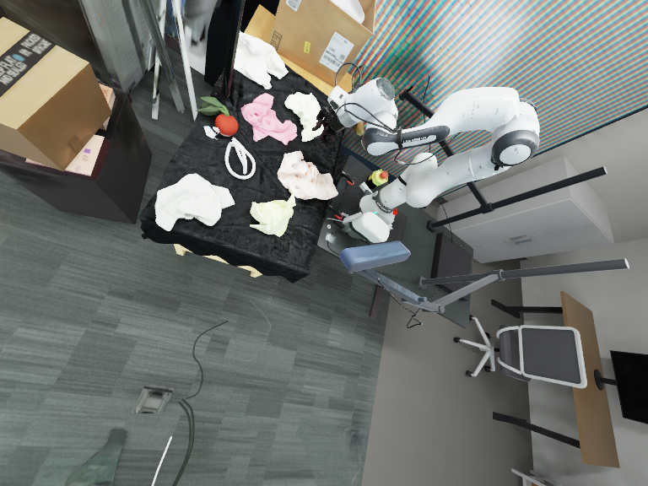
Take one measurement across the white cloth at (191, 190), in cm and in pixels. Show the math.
True size ≈ 15.4 cm
Opposite edges: (190, 174), (195, 218)
Apparent size = √((195 - 190)² + (218 - 174)²) = 44 px
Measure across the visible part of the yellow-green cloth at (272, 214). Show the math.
True size ≈ 15.5 cm
Opposite edges: (250, 213), (291, 215)
Apparent size = √((291 - 250)² + (215 - 213)²) = 41 px
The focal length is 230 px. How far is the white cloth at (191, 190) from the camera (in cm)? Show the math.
Depth = focal length × true size / apparent size = 230 × 15.4 / 44 = 80.5 cm
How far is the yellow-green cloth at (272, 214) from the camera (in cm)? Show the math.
Depth = focal length × true size / apparent size = 230 × 15.5 / 41 = 87.0 cm
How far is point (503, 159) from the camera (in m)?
0.679
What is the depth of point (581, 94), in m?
1.464
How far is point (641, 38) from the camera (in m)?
1.188
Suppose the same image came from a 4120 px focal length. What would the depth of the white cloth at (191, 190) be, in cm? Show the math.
Depth = focal length × true size / apparent size = 4120 × 15.4 / 44 = 1442.0 cm
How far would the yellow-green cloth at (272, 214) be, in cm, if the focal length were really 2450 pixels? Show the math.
Depth = focal length × true size / apparent size = 2450 × 15.5 / 41 = 926.2 cm
